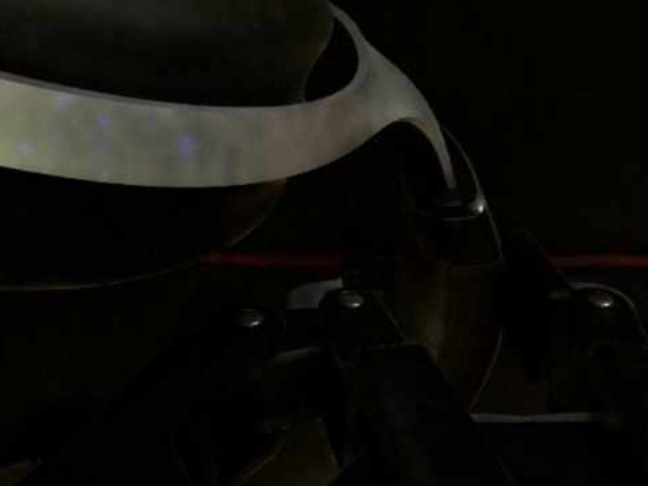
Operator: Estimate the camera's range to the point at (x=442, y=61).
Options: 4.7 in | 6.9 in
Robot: 6.9 in
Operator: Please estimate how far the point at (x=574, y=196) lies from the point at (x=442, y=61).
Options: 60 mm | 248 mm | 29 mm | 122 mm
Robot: 60 mm
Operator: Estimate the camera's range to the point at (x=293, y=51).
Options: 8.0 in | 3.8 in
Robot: 3.8 in
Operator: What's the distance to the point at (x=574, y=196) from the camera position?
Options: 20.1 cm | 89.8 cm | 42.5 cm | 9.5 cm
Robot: 20.1 cm
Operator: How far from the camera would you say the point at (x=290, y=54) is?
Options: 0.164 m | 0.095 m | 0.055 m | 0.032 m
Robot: 0.095 m
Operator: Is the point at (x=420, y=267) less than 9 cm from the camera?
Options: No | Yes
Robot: No
